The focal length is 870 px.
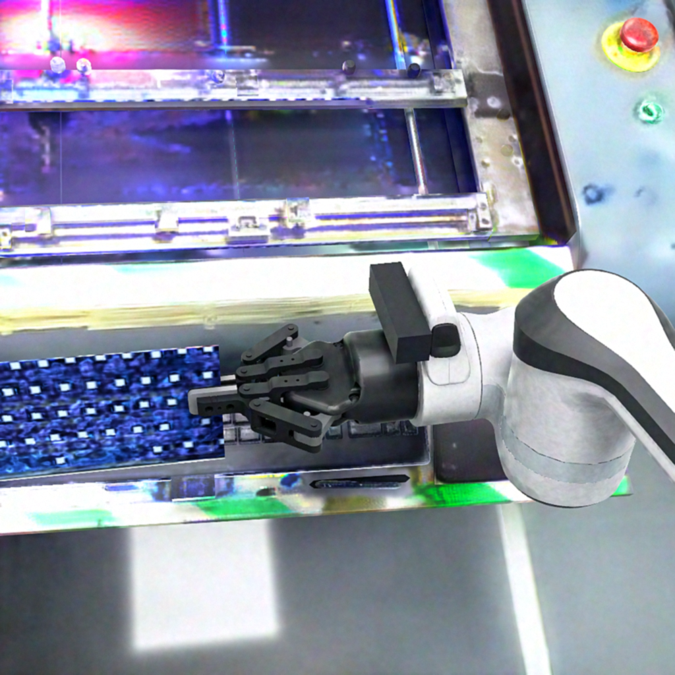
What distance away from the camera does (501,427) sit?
647mm

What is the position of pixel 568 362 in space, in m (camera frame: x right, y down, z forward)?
(0.146, 0.016, 0.547)

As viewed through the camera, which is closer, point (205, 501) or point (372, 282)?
point (372, 282)

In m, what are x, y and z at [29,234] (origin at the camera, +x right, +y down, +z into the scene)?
(-0.286, -0.095, 0.805)

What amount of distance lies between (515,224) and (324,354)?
31.1 centimetres

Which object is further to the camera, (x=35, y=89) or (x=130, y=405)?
(x=35, y=89)

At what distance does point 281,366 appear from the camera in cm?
67.4

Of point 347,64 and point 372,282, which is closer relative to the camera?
point 372,282

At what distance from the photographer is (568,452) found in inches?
23.31

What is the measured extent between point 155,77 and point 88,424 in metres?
0.40

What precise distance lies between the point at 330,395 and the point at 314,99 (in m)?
0.39

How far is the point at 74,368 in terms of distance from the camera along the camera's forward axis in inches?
24.79

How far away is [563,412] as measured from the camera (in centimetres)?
57.4

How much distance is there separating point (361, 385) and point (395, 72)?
427mm

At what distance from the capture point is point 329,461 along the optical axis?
90.1 centimetres

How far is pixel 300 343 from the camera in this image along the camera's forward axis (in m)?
0.71

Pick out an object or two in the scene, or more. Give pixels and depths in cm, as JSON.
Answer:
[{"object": "red emergency stop", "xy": [632, 38], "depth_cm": 88.1}, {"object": "metal rail", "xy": [203, 221], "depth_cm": 83.7}, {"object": "black pen", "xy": [390, 481], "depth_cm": 90.2}]

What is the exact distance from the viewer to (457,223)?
0.88 m
